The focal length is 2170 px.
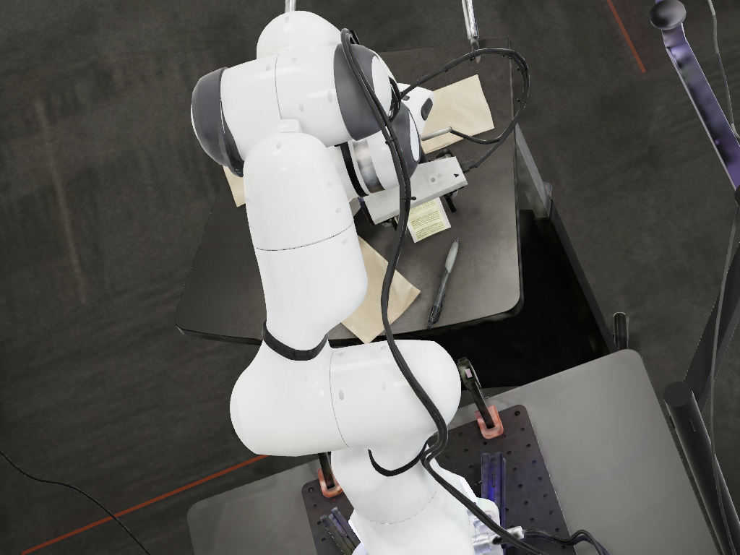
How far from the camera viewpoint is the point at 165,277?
437.8cm

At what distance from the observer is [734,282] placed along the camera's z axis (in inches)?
85.06

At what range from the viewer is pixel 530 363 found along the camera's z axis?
3811 millimetres

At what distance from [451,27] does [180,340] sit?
88.3 centimetres

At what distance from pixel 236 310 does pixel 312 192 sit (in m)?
0.78

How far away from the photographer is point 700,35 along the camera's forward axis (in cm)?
433.1

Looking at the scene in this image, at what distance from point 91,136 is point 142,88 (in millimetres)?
153

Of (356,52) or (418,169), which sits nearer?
(356,52)

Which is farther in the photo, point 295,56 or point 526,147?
point 526,147

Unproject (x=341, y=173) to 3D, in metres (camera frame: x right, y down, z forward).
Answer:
(-0.036, -0.129, 2.706)

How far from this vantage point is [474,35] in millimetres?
3139

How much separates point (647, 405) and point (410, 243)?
1.486ft

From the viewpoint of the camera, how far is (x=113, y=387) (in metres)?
4.26

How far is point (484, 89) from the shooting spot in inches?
122.42

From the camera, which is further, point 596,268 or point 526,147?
point 596,268

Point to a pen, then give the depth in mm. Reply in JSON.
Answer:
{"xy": [452, 256], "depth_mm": 2948}

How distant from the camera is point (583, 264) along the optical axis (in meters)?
4.10

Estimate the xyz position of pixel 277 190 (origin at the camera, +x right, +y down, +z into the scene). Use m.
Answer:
(-0.096, -0.090, 2.257)
